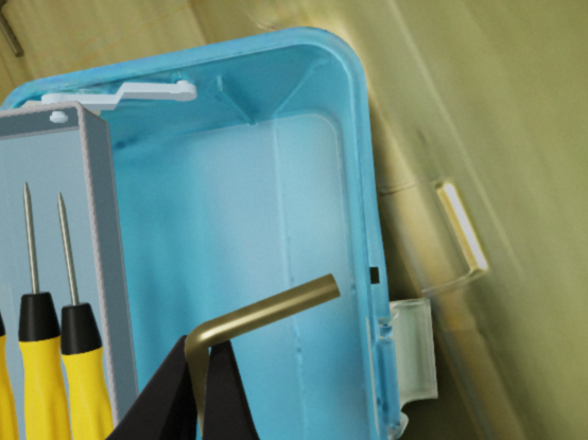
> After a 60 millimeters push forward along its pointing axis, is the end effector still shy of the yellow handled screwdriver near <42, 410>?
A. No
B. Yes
A
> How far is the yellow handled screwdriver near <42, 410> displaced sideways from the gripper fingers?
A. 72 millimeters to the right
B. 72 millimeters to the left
B
